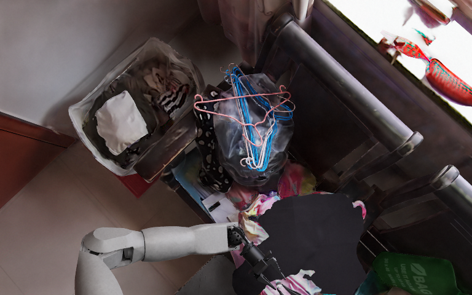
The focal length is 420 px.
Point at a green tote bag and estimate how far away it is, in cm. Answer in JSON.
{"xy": [412, 268], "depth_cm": 161.6}
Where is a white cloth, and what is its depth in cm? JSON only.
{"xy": [118, 136], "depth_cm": 173.1}
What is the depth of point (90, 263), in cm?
110.0
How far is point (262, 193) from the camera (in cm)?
171.1
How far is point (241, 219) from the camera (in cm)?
167.5
